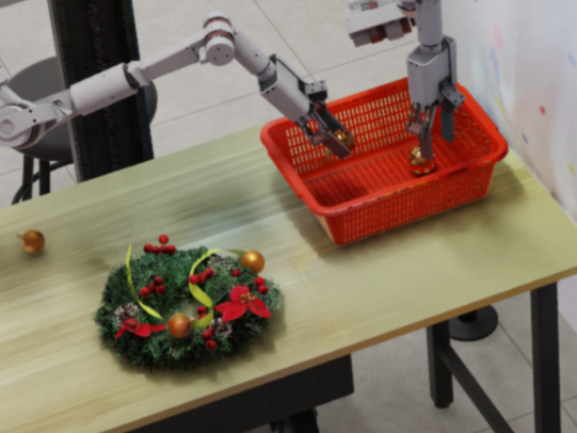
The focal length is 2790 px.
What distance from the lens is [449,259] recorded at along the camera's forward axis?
4582 millimetres

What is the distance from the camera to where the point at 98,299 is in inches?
180.17

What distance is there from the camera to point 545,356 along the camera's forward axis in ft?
15.486

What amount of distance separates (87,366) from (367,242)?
0.523m

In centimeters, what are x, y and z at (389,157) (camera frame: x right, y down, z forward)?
(17.4, -10.2, 479.7)

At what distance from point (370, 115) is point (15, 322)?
717 millimetres

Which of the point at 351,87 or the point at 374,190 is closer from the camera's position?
the point at 374,190

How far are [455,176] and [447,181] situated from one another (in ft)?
0.054

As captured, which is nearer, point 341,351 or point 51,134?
point 341,351

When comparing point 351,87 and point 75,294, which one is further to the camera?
point 351,87

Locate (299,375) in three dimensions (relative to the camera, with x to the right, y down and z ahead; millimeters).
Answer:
(19, 289, 5058)

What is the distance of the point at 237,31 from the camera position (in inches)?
176.66

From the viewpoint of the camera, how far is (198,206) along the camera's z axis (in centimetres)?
474.1

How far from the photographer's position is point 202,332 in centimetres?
441.7

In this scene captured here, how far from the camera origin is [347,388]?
5.127 meters

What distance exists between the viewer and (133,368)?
4.440 metres

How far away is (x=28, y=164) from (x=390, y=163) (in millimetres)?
1135
